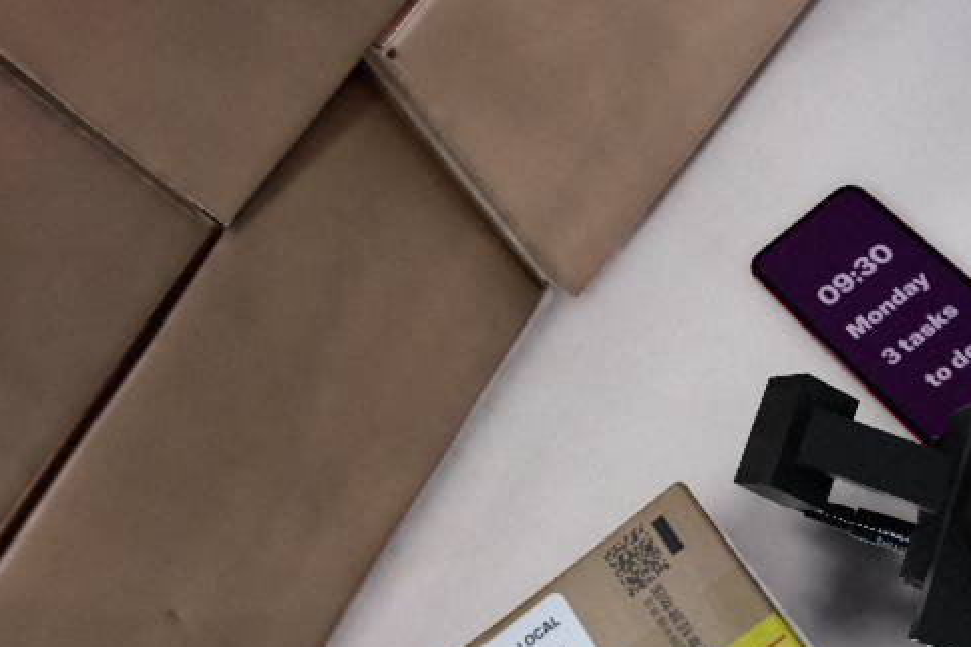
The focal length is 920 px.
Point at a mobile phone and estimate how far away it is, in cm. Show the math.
Pixel: (817, 278)
Endpoints: (852, 379), (960, 271)
Span in the image = √((960 − 852)² + (379 − 271)²) = 153 px
Actual span ≈ 7.7 cm
Depth = focal length × actual span ÷ span in the image = 920 × 7.7 ÷ 153 = 46.3 cm
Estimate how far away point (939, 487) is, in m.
0.30
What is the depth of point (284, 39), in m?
0.33
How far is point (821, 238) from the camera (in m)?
0.50
